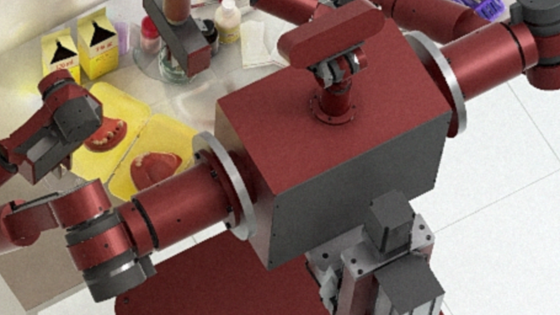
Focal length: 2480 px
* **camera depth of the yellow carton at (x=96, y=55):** 4.25 metres
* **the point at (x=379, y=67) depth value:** 3.71 metres
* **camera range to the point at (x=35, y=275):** 4.15 metres
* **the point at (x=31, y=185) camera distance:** 4.22 metres
